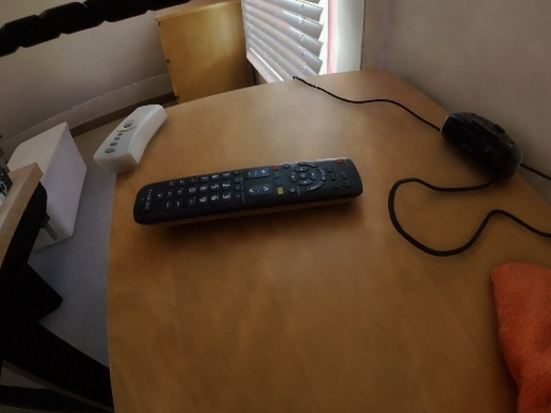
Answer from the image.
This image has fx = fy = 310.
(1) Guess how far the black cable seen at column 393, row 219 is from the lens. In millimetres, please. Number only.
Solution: 227
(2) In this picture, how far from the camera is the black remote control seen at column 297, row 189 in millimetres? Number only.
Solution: 267
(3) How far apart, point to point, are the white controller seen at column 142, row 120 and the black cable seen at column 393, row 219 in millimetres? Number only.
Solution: 336
